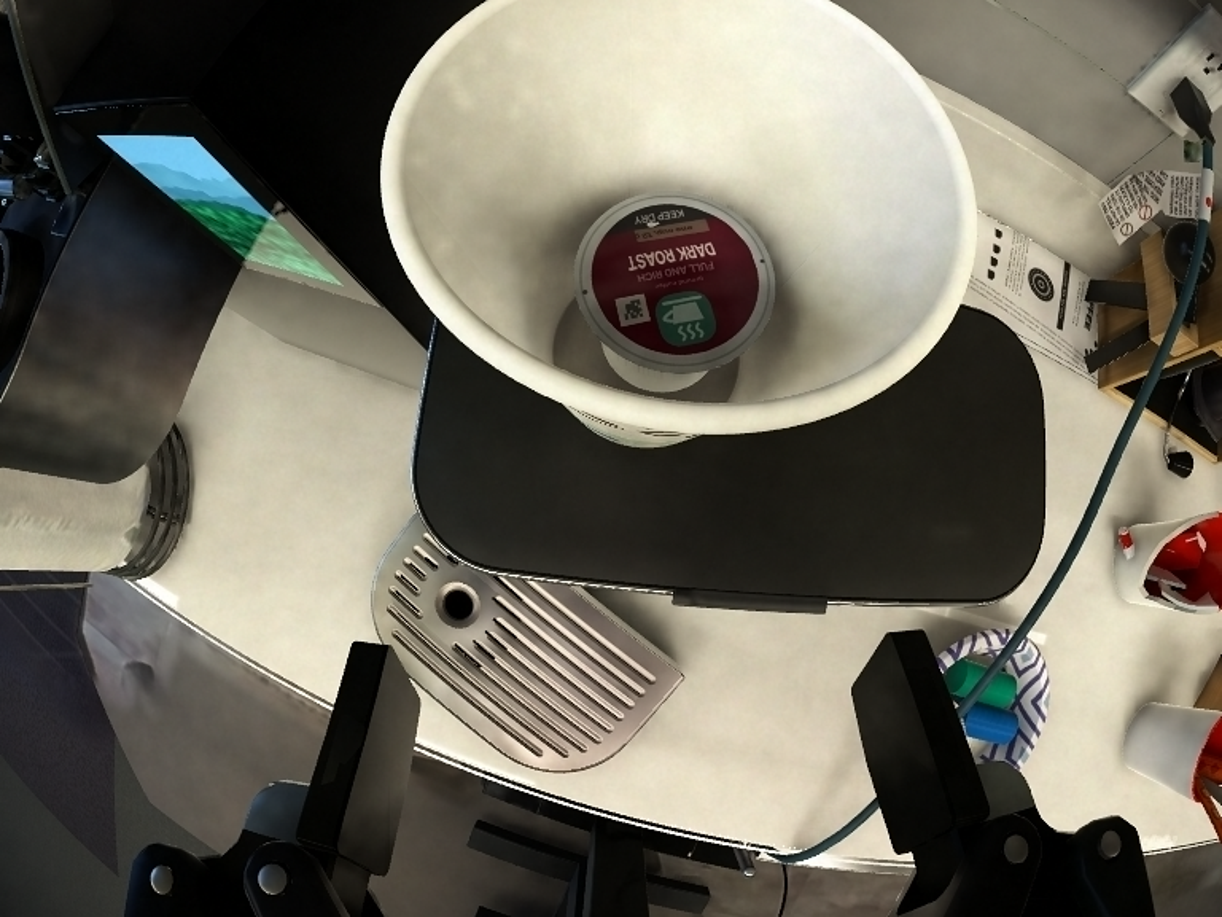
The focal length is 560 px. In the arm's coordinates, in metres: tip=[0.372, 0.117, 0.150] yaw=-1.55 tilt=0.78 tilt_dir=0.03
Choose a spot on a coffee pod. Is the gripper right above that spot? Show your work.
Coffee pod: pixel (673, 304)
Spot straight below the gripper: (632, 586)
Error right in the picture ≈ 0.007 m
Error up in the picture ≈ 0.069 m
Picture right, in the arm's axes = (cos(yaw), sin(yaw)) = (cos(-1.55), sin(-1.55)) = (0.021, -1.000)
Picture up, in the arm's axes = (-sin(yaw), cos(yaw)) = (1.000, 0.021)
Move = error right * picture right + error up * picture up = 0.007 * (0.021, -1.000) + 0.069 * (1.000, 0.021) = (0.069, -0.006) m
Goal = tip + move = (0.372, 0.117) + (0.069, -0.006) = (0.441, 0.111) m
Distance to move = sqrt(0.069^2 + (-0.006)^2) = 0.069 m
Lined up (within 0.02 m)? 0.069 >= 0.02, so no
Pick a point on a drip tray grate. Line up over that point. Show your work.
Drip tray grate: pixel (481, 628)
Spot straight below the gripper: (632, 586)
Error right in the picture ≈ -0.090 m
Error up in the picture ≈ -0.046 m
Picture right, in the arm's axes = (cos(yaw), sin(yaw)) = (cos(-1.55), sin(-1.55)) = (0.021, -1.000)
Picture up, in the arm's axes = (-sin(yaw), cos(yaw)) = (1.000, 0.021)
Move = error right * picture right + error up * picture up = -0.090 * (0.021, -1.000) + (-0.046) * (1.000, 0.021) = (-0.048, 0.089) m
Goal = tip + move = (0.372, 0.117) + (-0.048, 0.089) = (0.324, 0.206) m
Distance to move = sqrt((-0.048)^2 + 0.089^2) = 0.101 m
Lined up to begin with (within 0.02 m)? 0.101 >= 0.02, so no
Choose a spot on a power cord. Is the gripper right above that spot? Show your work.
Power cord: pixel (1200, 236)
Spot straight below the gripper: (632, 586)
Error right in the picture ≈ 0.363 m
Error up in the picture ≈ 0.181 m
Picture right, in the arm's axes = (cos(yaw), sin(yaw)) = (cos(-1.55), sin(-1.55)) = (0.021, -1.000)
Picture up, in the arm's axes = (-sin(yaw), cos(yaw)) = (1.000, 0.021)
Move = error right * picture right + error up * picture up = 0.363 * (0.021, -1.000) + 0.181 * (1.000, 0.021) = (0.189, -0.359) m
Goal = tip + move = (0.372, 0.117) + (0.189, -0.359) = (0.561, -0.242) m
Distance to move = sqrt(0.189^2 + (-0.359)^2) = 0.406 m
Lined up (within 0.02 m)? 0.406 >= 0.02, so no
